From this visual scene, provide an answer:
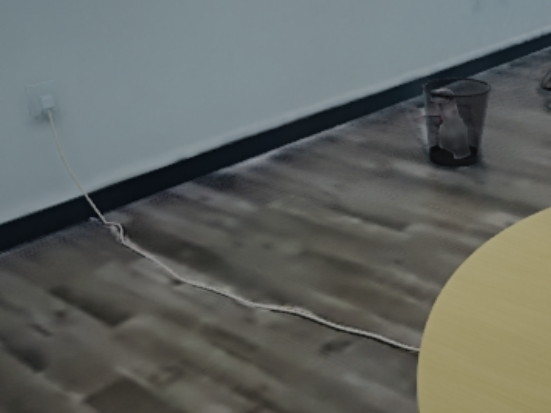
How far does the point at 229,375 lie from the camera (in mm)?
1646

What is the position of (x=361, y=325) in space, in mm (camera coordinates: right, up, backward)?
(198, -273, -1779)

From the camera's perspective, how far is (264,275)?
2035mm

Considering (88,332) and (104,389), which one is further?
(88,332)

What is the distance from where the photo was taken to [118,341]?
1.80 m

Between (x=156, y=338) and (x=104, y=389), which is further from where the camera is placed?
(x=156, y=338)

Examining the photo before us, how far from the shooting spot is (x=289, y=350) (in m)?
1.71

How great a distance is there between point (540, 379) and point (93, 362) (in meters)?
1.45

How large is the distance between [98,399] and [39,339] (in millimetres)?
294

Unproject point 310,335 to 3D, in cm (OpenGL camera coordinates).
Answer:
(8.1, -28.9, -176.0)

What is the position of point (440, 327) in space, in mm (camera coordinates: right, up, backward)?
(95, -70, -444)

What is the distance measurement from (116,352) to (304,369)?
1.370 ft

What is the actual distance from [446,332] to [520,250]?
0.12 meters

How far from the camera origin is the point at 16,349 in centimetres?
180.0

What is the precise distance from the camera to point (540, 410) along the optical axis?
0.37 meters

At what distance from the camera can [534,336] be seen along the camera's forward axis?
1.405ft

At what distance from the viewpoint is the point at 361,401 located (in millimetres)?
1529

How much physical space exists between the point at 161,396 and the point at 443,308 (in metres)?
1.22

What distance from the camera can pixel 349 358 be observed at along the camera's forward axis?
1667mm

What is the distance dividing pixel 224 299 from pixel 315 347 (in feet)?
1.03
